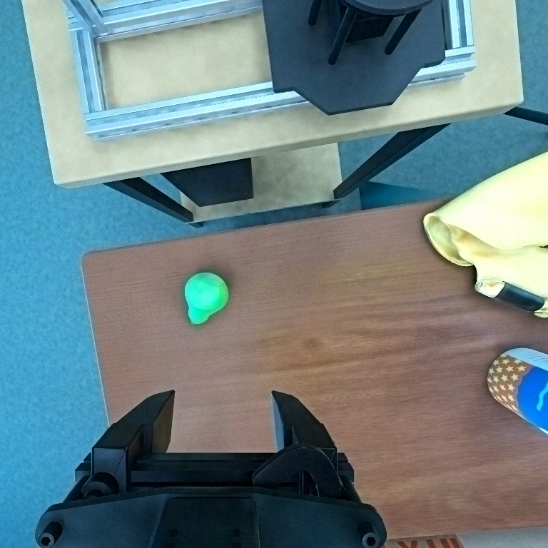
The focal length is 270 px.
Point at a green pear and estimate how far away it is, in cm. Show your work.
Pixel: (205, 298)
Opposite edges: (203, 272), (210, 315)
Apparent span = sqrt((210 - 203)**2 + (315 - 272)**2) = 44 px
Actual span ~ 4.0 cm
Depth = focal length * actual span / apparent span = 270 * 4.0 / 44 = 24.5 cm
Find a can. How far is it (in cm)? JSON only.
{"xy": [545, 384], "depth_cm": 21.3}
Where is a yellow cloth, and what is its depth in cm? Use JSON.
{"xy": [506, 220], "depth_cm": 23.0}
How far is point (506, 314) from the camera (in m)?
0.26
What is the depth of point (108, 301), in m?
0.28
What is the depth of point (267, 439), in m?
0.28
